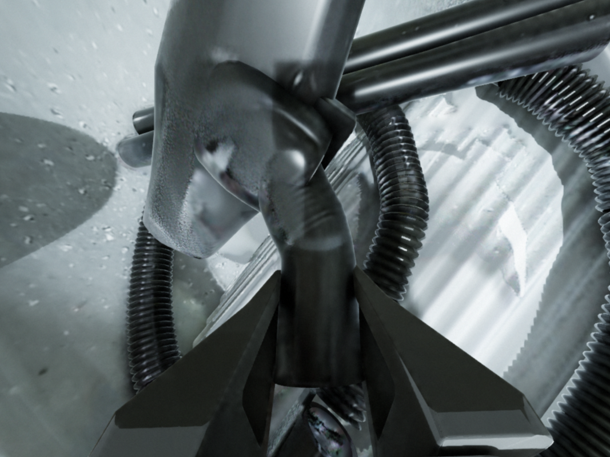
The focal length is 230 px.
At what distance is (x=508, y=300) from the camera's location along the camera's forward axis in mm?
176

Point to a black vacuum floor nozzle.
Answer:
(278,140)

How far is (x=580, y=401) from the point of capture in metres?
0.127

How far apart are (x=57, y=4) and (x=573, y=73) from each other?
0.404m

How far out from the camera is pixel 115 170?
0.279 m

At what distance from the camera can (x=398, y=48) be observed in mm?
174

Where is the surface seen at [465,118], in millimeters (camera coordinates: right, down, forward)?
(160, -109, 217)

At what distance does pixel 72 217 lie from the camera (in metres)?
0.249

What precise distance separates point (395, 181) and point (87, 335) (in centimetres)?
30.0

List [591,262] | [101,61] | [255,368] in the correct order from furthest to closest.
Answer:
1. [101,61]
2. [591,262]
3. [255,368]

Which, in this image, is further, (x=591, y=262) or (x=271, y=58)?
(x=591, y=262)

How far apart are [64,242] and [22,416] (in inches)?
5.47

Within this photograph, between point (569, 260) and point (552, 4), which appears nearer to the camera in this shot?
point (552, 4)

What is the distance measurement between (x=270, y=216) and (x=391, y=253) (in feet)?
0.318

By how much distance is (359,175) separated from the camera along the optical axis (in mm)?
234

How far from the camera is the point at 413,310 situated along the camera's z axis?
197mm

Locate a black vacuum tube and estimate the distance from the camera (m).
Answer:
[370,91], 0.176 m

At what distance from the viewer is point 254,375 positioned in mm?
93

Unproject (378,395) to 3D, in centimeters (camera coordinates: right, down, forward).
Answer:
(2.7, 6.0, 8.3)
